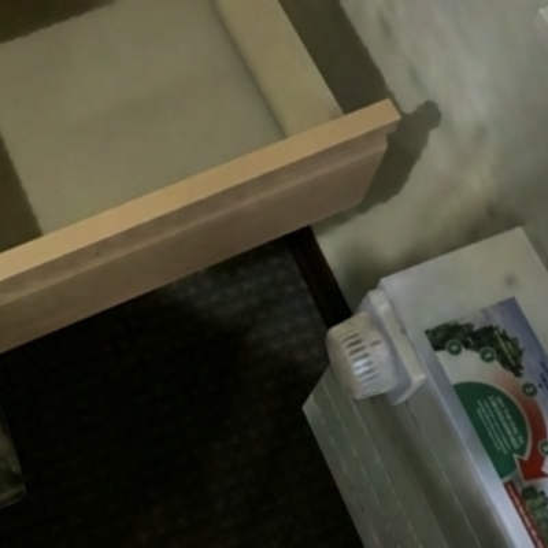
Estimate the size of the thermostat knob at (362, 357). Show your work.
Physical span ≈ 6.2 cm
Endpoints: (343, 320), (380, 393)
Span in pixels = √((380 − 343)² + (393 − 320)²) = 82 px
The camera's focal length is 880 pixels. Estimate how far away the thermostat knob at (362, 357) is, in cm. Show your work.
Depth = focal length × physical span ÷ span in pixels = 880 × 6.2 ÷ 82 = 66.5 cm
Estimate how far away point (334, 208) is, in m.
0.771
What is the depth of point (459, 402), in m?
0.634
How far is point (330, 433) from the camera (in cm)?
98.2
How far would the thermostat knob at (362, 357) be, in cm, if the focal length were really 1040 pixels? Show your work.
Depth = focal length × physical span ÷ span in pixels = 1040 × 6.2 ÷ 82 = 78.6 cm
